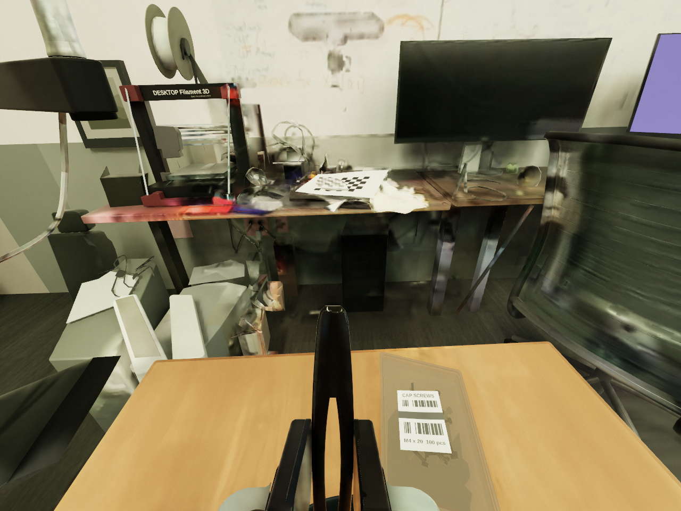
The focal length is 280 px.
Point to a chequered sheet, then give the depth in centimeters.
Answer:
(366,189), 103.1 centimeters

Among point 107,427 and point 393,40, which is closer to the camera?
point 107,427

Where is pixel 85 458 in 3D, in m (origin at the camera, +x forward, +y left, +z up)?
(0.966, 0.894, -0.712)

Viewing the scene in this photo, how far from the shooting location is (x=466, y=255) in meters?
1.778

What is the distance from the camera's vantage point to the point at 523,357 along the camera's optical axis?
400 millimetres

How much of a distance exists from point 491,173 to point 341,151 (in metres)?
0.748

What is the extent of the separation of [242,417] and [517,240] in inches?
74.46

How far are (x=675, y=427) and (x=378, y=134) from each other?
140.5cm

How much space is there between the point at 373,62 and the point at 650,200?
45.87 inches

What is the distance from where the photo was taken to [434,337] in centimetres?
142.3

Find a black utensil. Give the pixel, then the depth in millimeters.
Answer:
[325, 360], 98 millimeters

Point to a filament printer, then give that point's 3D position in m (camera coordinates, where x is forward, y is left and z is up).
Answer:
(179, 185), at (1.022, 0.600, 0.260)

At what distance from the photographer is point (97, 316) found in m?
0.970

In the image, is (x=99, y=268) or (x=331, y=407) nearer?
(x=331, y=407)

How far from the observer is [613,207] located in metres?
0.601

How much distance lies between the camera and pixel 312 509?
0.676 ft

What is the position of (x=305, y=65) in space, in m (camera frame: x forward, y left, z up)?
(1.270, 0.161, 0.876)

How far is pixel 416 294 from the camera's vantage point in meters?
1.740

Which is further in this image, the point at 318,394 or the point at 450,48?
the point at 450,48

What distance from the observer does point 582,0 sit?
1.180 metres
